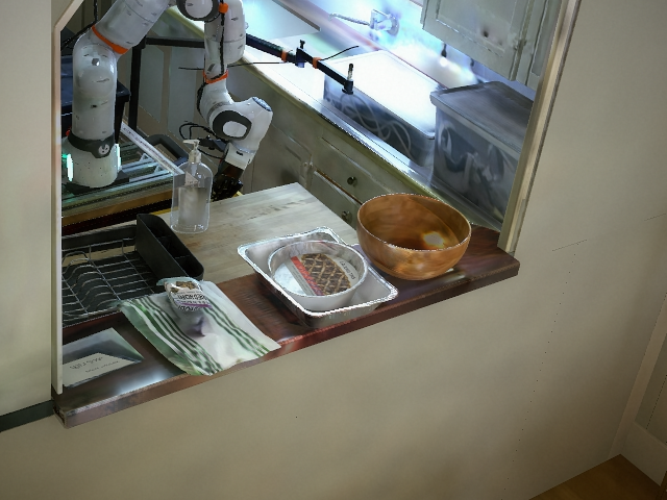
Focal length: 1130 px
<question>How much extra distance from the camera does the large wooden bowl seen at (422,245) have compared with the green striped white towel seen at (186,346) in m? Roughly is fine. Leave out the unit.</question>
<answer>0.4</answer>
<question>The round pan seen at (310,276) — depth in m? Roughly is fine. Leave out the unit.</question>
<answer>2.6</answer>
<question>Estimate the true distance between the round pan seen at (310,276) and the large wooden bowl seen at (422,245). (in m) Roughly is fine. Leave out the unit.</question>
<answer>0.3</answer>
